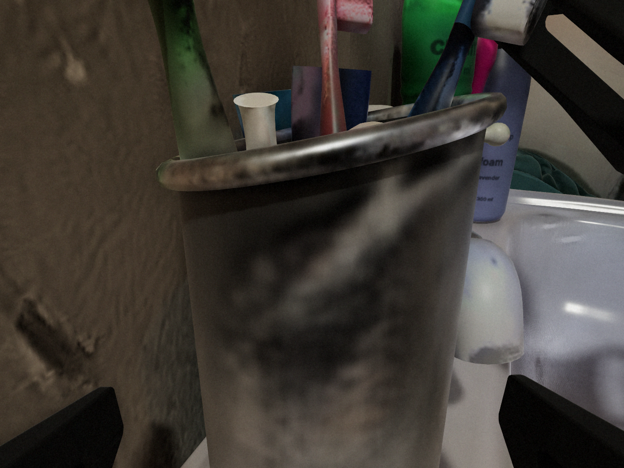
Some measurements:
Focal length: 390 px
Looking at this photo, what's the depth of the small white tube at (x=257, y=107)?
=> 5.4 centimeters.
At what distance from the camera does the pink toothbrush at (x=362, y=18) appear?
=> 11.5 centimeters.
How far does pixel (x=251, y=73) lie from the point of view of this shot?
=> 13.8 centimeters.
What's the depth of the steel toothbrush cup at (x=300, y=342) in this frame?
=> 6.5 centimeters.
How far is pixel (x=6, y=320) from me, looking through this camera?
=> 8.0 centimeters.
